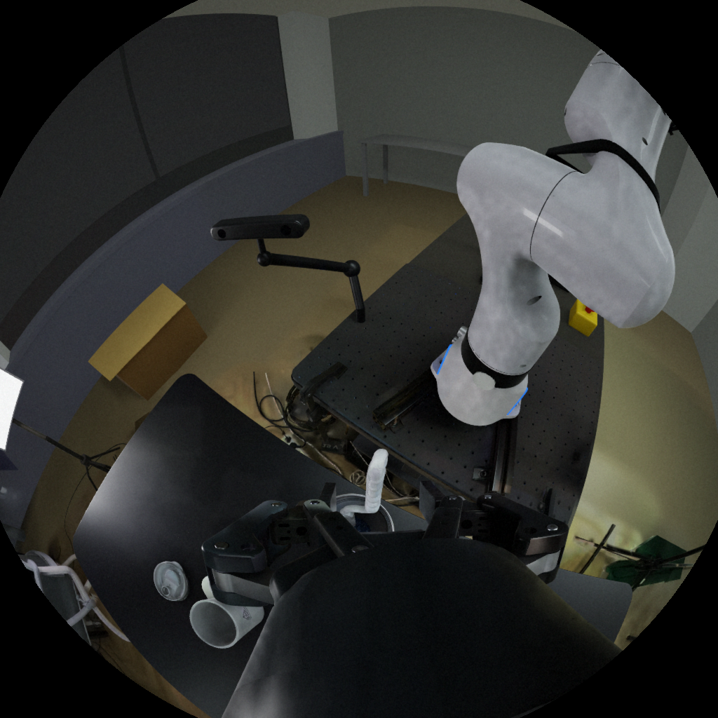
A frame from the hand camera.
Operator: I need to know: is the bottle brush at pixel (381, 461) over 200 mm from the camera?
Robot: no
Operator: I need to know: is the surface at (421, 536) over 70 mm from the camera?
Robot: yes
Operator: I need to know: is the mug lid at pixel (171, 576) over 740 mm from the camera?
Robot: no
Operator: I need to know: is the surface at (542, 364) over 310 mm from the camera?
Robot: yes
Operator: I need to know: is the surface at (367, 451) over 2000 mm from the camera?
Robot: no
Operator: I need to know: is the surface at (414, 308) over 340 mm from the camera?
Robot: yes
